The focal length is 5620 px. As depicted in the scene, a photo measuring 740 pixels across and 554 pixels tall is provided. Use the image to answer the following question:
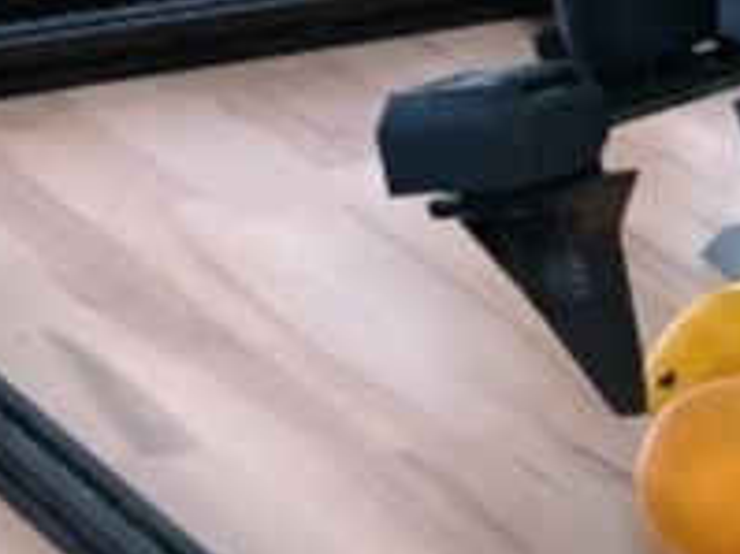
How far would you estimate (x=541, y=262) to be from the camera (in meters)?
1.53

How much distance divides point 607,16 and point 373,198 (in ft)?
1.10

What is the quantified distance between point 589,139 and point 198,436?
22.3cm

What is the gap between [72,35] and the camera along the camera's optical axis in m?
1.94

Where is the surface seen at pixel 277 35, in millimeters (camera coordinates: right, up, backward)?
(-33, 85, -1981)

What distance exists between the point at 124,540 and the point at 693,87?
0.20 metres

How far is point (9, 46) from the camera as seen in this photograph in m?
1.93

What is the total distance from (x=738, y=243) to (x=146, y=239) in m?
0.19

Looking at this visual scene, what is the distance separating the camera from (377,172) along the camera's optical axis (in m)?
1.87

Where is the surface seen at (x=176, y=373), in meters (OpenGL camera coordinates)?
(-0.059, -0.029, -1.707)

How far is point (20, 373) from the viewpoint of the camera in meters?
1.71

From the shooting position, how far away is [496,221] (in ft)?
5.01

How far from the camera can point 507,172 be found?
58.06 inches

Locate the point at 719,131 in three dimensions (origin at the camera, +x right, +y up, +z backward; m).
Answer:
(0.119, 0.049, -1.915)

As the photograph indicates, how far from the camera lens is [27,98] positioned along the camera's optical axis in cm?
193.6

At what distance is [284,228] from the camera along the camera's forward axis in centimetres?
182.3
